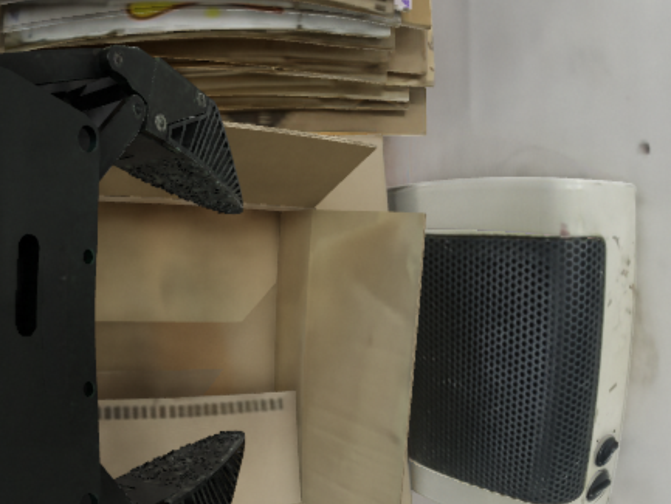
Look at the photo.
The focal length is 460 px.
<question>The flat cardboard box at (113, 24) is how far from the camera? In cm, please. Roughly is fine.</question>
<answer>I'd say 26 cm.</answer>
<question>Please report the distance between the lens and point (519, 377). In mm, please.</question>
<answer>Point (519, 377) sits about 366 mm away.</answer>
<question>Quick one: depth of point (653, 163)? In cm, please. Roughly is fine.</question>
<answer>I'd estimate 33 cm.</answer>
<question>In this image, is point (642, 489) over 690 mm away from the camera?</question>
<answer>no</answer>
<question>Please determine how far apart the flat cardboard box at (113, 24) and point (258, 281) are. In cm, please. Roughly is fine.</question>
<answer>Approximately 24 cm.</answer>
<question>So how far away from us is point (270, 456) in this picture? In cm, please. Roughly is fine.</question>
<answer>Point (270, 456) sits about 34 cm away.</answer>
